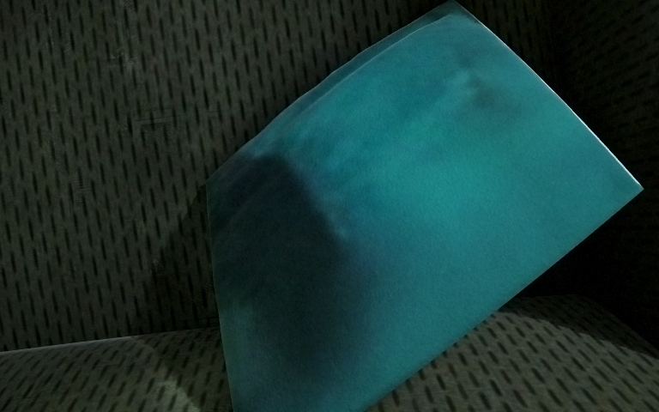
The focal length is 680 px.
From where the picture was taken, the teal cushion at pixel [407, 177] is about 14.6 in away.
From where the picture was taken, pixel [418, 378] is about 15.4 in away.
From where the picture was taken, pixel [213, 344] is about 18.3 in away.
